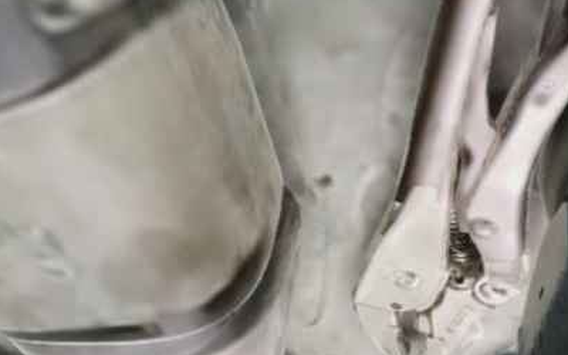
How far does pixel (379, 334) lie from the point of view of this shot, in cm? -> Approximately 19.8 centimetres.
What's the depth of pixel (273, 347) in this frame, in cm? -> 15.5 centimetres, roughly.
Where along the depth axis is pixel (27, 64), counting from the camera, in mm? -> Estimated at 94 millimetres.
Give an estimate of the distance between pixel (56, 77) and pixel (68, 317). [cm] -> It's about 6.1 centimetres.
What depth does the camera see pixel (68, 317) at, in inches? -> Around 5.1 inches.
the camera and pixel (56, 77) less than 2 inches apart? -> No.
